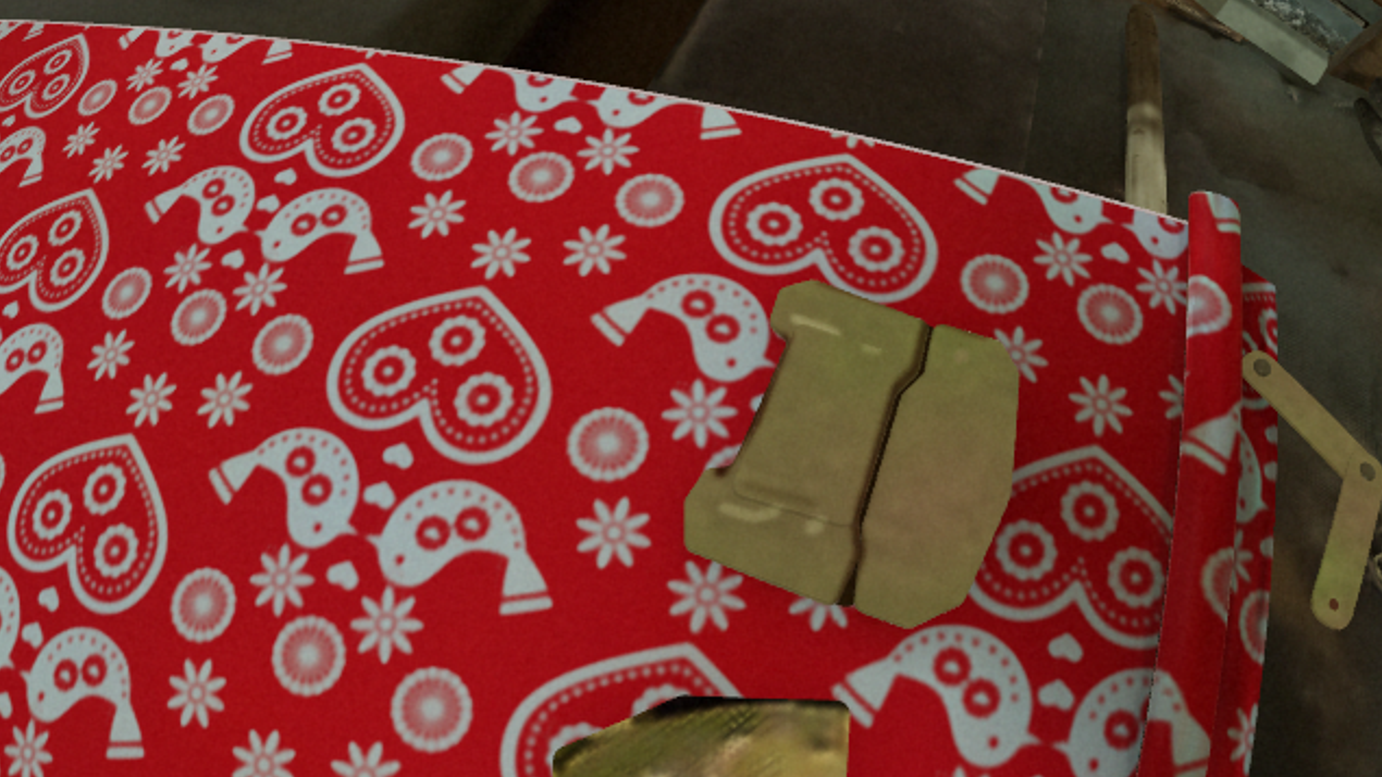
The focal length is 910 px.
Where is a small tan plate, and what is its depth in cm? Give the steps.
Position in the image: (902, 536)
Edges: (755, 412), (1005, 508)
Size in the image = sqrt((1005 - 755)^2 + (508 - 412)^2) = 268 px
Real size ≈ 6.4 cm
Distance from the camera = focal length * real size / size in the image = 910 * 6.4 / 268 = 21.7 cm
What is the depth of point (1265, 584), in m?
0.21
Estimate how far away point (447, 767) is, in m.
0.18
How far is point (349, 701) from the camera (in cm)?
19.2
